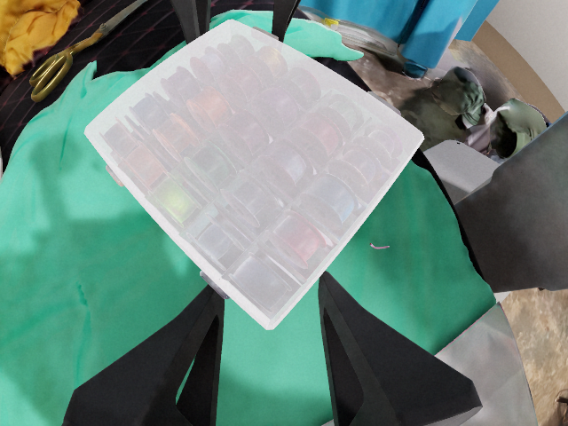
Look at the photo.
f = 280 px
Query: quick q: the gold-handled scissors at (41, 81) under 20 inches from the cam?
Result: Yep.
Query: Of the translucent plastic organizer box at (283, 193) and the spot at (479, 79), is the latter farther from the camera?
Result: Yep.
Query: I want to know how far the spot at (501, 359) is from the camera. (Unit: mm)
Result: 156 millimeters.
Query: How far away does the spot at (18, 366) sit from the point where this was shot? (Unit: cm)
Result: 14.0 centimeters.
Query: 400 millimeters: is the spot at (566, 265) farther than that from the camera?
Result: Nope.
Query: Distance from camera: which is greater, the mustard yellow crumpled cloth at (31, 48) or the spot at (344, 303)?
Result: The mustard yellow crumpled cloth at (31, 48).
